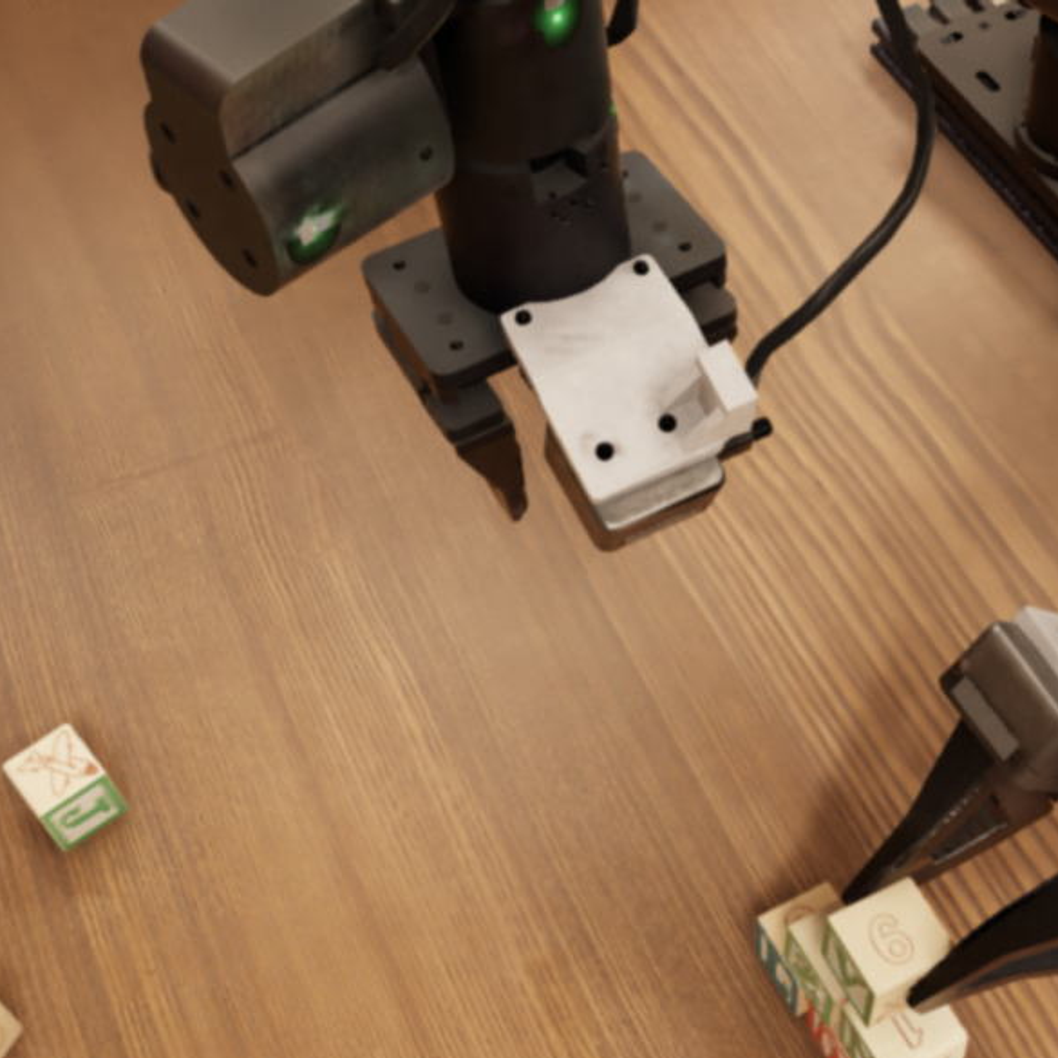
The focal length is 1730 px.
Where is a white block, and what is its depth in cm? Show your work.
Location: (80, 784)
Opposite edges: (34, 743), (97, 831)
Size in pixels = sqrt((97 - 34)**2 + (831 - 743)**2) = 108 px
True size ~ 4.2 cm
Depth = focal length * true size / size in pixels = 1730 * 4.2 / 108 = 67.3 cm
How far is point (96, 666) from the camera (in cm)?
71.9
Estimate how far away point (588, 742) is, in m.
0.69
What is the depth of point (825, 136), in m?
0.86
